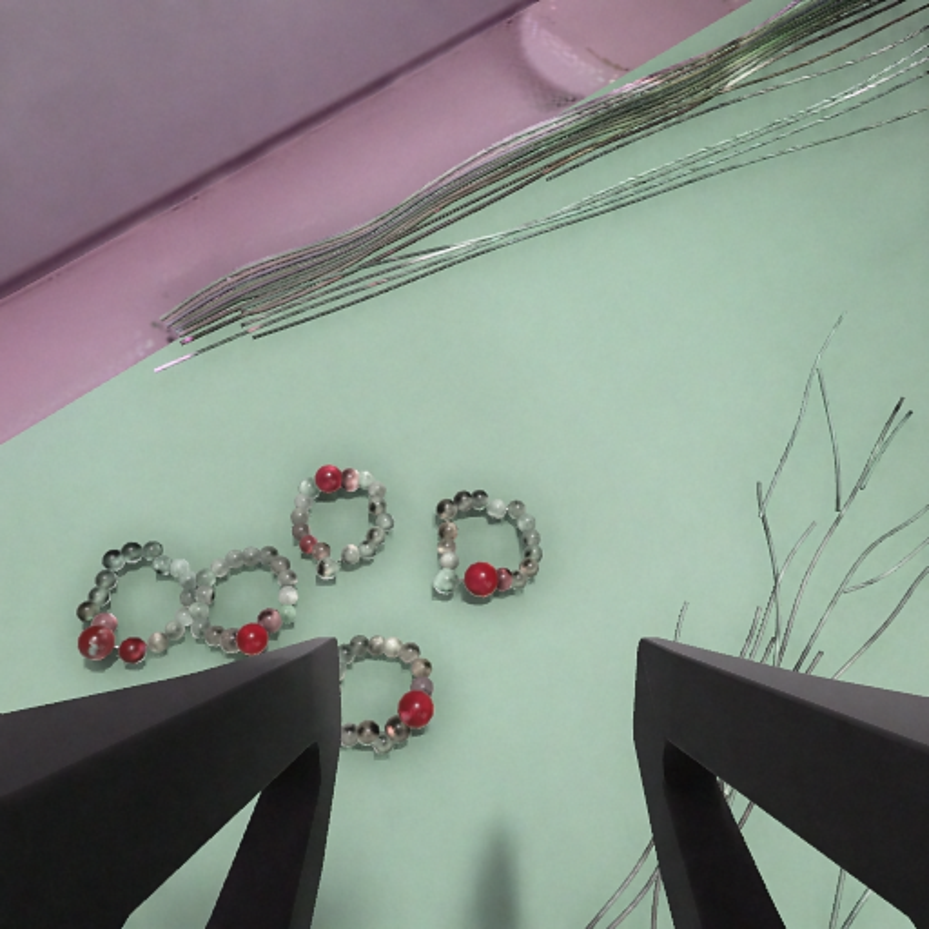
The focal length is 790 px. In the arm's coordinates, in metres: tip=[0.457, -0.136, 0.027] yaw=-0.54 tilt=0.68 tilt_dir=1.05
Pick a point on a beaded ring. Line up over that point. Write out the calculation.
Beaded ring: pixel (418, 695)
Going straight down, the gripper lands at: (486, 741)
Error right in the image ≈ -0.014 m
Error up in the image ≈ 0.009 m
Image right, in the arm's axes = (cos(yaw), sin(yaw)) = (cos(-0.54), sin(-0.54)) = (0.858, -0.514)
Image up, in the arm's axes = (-sin(yaw), cos(yaw)) = (0.514, 0.858)
Move = error right · image right + error up · image up = -0.014 · (0.858, -0.514) + 0.009 · (0.514, 0.858) = (-0.007, 0.015) m
New position = tip + move = (0.457, -0.136) + (-0.007, 0.015) = (0.450, -0.121) m
Length of the move = √((-0.007)² + 0.015²) = 0.017 m
Lined up to begin with (within 0.02 m)? 0.017 < 0.02, so yes
